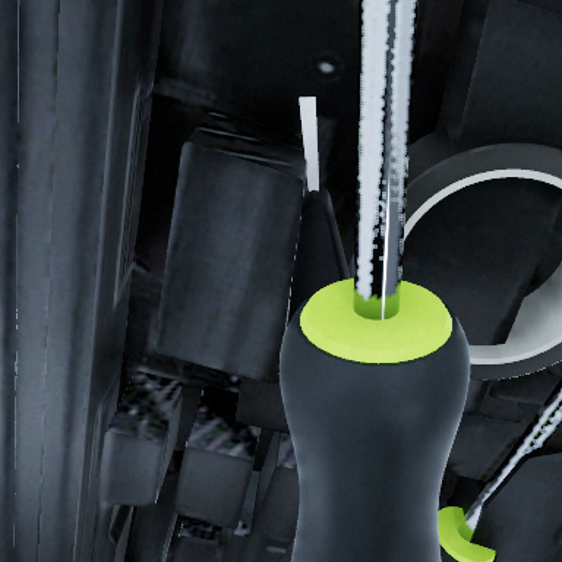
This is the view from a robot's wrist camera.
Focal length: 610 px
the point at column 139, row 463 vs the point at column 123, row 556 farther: the point at column 123, row 556
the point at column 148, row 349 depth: 161 mm
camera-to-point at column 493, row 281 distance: 118 mm
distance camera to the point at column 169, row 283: 124 mm
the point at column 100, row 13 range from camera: 96 mm
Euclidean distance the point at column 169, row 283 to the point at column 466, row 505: 103 mm
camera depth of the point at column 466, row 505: 165 mm
